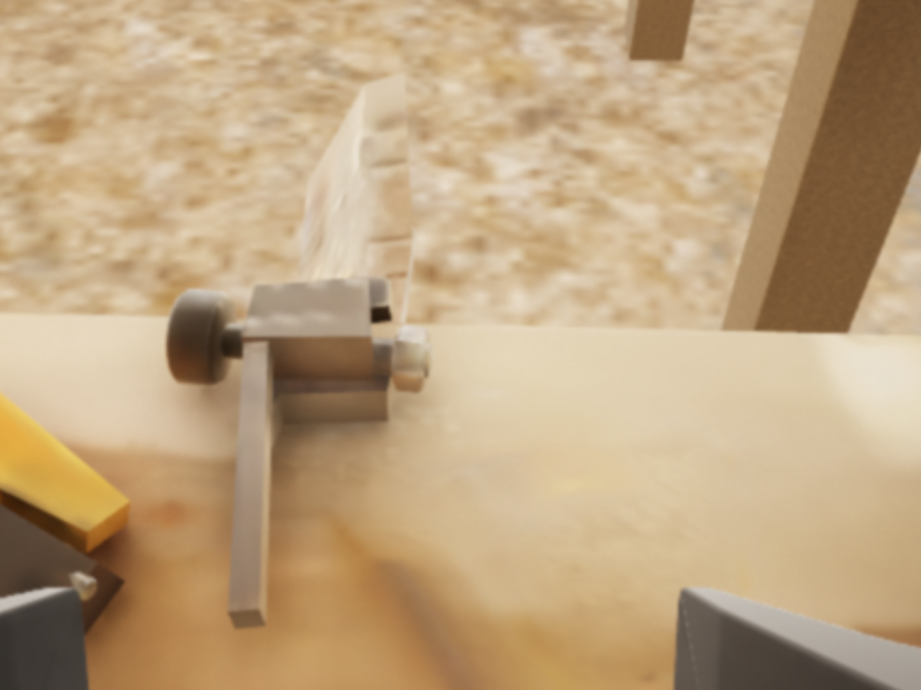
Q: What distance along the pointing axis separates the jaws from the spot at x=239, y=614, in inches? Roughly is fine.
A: 4
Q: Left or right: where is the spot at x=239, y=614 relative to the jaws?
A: left
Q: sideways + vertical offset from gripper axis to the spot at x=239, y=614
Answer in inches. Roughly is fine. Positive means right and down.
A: -1, 2
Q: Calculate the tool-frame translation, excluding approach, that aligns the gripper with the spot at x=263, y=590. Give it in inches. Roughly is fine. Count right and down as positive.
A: -1, 2
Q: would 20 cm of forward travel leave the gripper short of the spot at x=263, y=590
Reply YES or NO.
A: NO
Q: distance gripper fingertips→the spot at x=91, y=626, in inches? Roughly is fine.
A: 6
